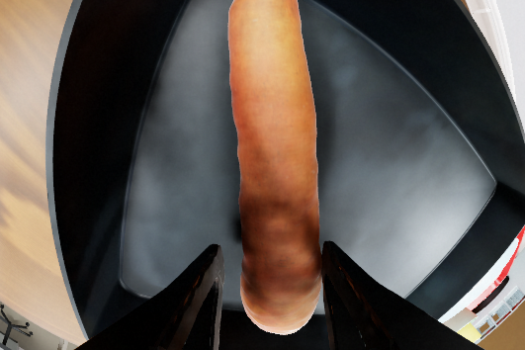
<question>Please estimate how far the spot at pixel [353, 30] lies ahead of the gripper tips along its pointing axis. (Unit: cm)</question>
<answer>2.0 cm</answer>
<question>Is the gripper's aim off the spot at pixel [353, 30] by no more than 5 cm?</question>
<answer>nope</answer>
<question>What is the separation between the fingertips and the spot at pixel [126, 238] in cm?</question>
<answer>6.9 cm</answer>
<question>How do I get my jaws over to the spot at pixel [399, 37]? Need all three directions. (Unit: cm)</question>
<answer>right: 4.2 cm, up: 8.4 cm and forward: 0.9 cm</answer>
